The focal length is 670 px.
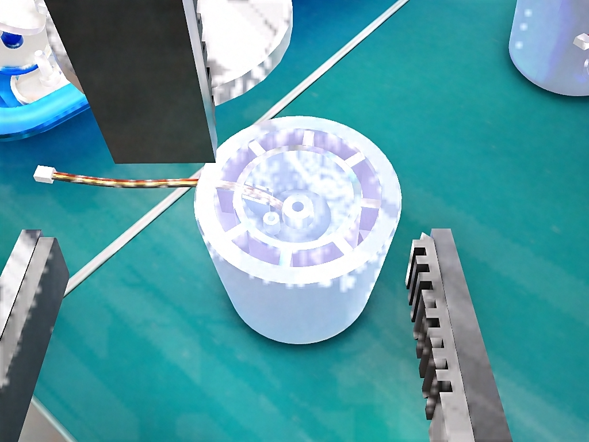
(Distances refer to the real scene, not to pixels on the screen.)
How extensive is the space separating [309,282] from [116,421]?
0.084m

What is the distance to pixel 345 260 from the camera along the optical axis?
0.590 feet

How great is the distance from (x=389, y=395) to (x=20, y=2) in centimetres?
21.3

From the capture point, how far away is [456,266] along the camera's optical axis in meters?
0.119

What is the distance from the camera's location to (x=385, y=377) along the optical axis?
217 mm

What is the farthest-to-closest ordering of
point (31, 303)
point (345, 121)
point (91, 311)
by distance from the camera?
point (345, 121)
point (91, 311)
point (31, 303)

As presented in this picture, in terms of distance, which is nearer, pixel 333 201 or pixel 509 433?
pixel 509 433

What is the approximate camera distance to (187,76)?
0.068 m

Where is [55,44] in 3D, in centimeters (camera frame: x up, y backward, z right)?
(2.2, -8.4, -3.0)

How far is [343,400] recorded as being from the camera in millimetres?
214

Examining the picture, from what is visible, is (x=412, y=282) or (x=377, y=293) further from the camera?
(x=377, y=293)

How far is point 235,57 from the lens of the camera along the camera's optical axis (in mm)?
82

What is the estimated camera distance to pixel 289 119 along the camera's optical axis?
207 mm

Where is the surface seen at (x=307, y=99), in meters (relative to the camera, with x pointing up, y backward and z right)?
(0.051, -0.283, 0.005)

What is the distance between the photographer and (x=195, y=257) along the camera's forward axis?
243mm

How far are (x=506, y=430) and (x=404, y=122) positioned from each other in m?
0.193

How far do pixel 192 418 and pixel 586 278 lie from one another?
144 mm
